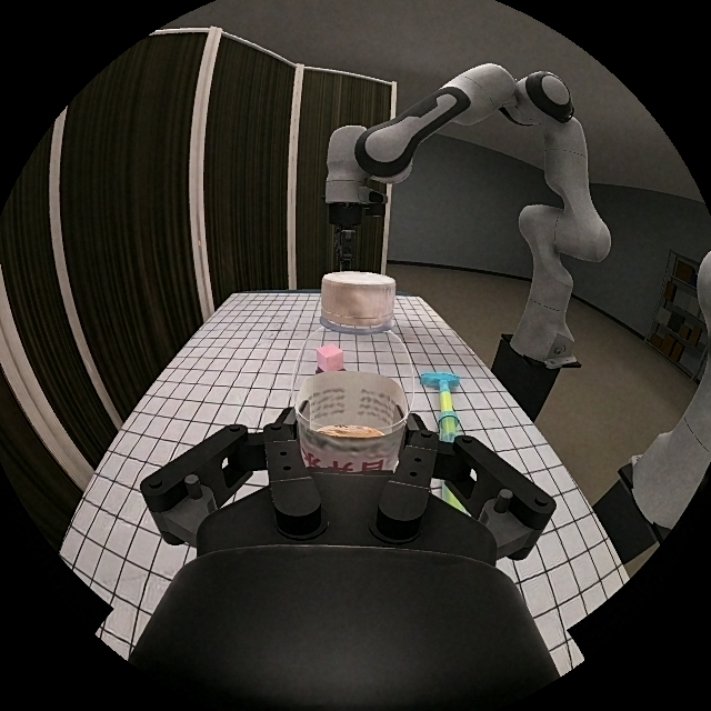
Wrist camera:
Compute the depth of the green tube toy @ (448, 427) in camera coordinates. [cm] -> Looks like 33.4 cm.
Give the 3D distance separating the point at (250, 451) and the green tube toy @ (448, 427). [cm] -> It comes to 29.3 cm.
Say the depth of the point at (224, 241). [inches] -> Depth: 32.3 in.
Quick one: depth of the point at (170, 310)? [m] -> Maybe 0.750 m.
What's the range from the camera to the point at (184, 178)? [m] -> 0.581 m, roughly.
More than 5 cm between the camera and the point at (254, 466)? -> Yes
